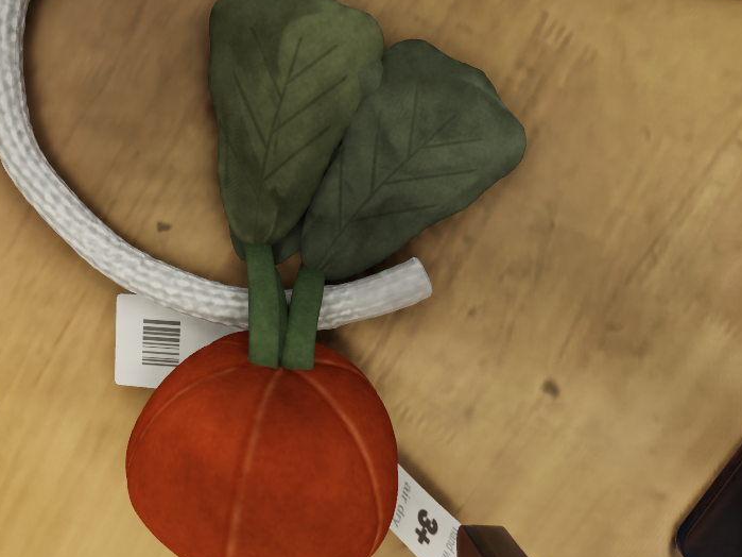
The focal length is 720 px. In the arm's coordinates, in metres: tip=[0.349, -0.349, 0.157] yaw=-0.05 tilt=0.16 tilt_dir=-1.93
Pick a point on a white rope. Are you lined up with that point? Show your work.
White rope: at (194, 296)
Where the gripper would land: (233, 409)
Offset right in the image: about -0.016 m
Offset up in the image: about 0.019 m
Image right, in the arm's axes = (cos(yaw), sin(yaw)) = (cos(-0.05), sin(-0.05)) = (0.999, -0.050)
Image up, in the arm's axes = (-sin(yaw), cos(yaw)) = (0.050, 0.999)
Move = offset right * image right + offset up * image up = -0.016 * (0.999, -0.050) + 0.019 * (0.050, 0.999) = (-0.015, 0.020) m
New position = tip + move = (0.349, -0.349) + (-0.015, 0.020) = (0.334, -0.329) m
Distance to move = sqrt((-0.015)^2 + 0.020^2) = 0.025 m
Lined up (within 0.02 m)? 0.025 >= 0.02, so no
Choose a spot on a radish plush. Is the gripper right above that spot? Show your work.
Radish plush: at (257, 483)
Where the gripper would land: (233, 409)
Offset right in the image: about 0.007 m
Offset up in the image: about -0.016 m
Image right, in the arm's axes = (cos(yaw), sin(yaw)) = (cos(-0.05), sin(-0.05)) = (0.999, -0.050)
Image up, in the arm's axes = (-sin(yaw), cos(yaw)) = (0.050, 0.999)
Move = offset right * image right + offset up * image up = 0.007 * (0.999, -0.050) + (-0.016) * (0.050, 0.999) = (0.006, -0.016) m
New position = tip + move = (0.349, -0.349) + (0.006, -0.016) = (0.355, -0.365) m
Distance to move = sqrt(0.006^2 + (-0.016)^2) = 0.017 m
Lined up (within 0.02 m)? 0.017 < 0.02, so yes
